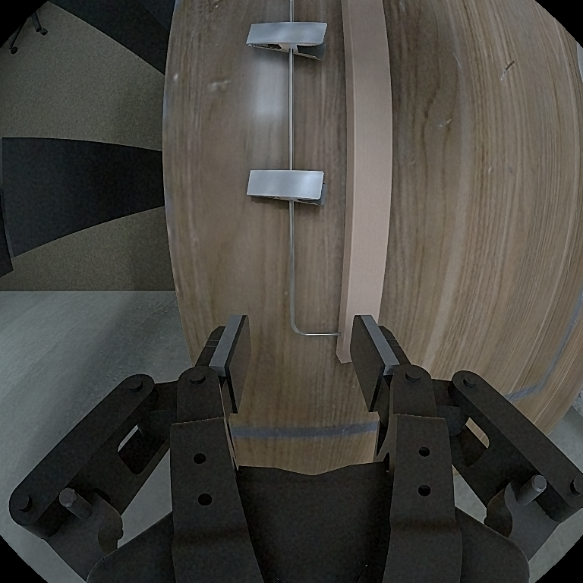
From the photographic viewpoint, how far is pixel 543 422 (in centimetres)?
31.1

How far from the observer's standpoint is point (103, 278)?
1.10 m

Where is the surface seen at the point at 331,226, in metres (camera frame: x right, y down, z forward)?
(0.027, -0.044, 0.171)

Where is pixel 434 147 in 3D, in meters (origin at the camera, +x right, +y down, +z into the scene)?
(0.101, -0.102, 0.146)

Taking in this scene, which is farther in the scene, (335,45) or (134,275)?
(134,275)

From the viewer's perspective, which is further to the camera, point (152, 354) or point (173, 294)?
point (173, 294)

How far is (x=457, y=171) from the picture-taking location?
0.15m

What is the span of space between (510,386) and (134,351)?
0.92 m

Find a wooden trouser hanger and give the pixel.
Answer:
(301,188)

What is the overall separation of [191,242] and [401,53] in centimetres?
20.6

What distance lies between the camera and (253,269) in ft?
0.60

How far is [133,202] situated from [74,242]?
100.8 centimetres

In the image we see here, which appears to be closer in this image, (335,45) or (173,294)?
(335,45)

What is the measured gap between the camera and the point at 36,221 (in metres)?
0.20

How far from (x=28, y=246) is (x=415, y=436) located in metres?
0.38

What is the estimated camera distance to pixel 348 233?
163 millimetres

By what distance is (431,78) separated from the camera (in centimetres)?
12.4

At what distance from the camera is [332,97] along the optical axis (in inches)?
5.34
